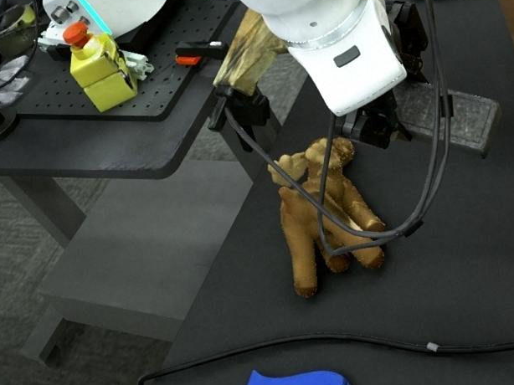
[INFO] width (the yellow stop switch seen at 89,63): 8 centimeters
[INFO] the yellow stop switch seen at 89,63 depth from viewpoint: 114 centimeters
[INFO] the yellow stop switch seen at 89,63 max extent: 13 centimeters
